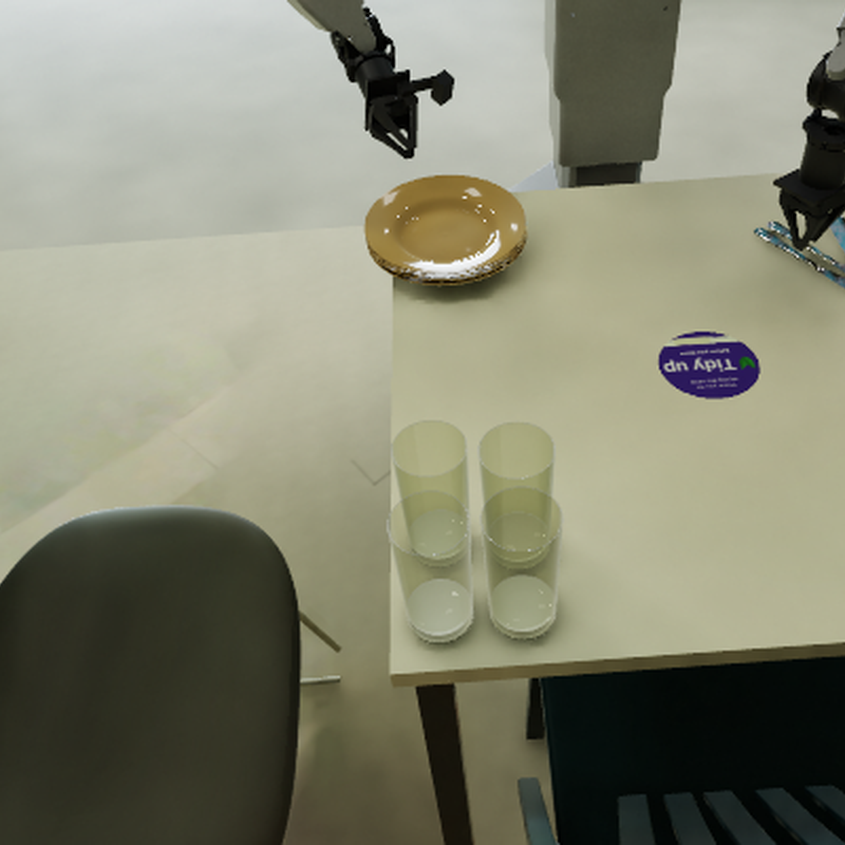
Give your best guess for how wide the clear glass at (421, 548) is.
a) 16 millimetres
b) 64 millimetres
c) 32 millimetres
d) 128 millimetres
b) 64 millimetres

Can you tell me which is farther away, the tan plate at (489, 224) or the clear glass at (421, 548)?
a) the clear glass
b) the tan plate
b) the tan plate

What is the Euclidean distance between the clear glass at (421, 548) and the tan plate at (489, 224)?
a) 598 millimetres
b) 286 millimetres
a) 598 millimetres

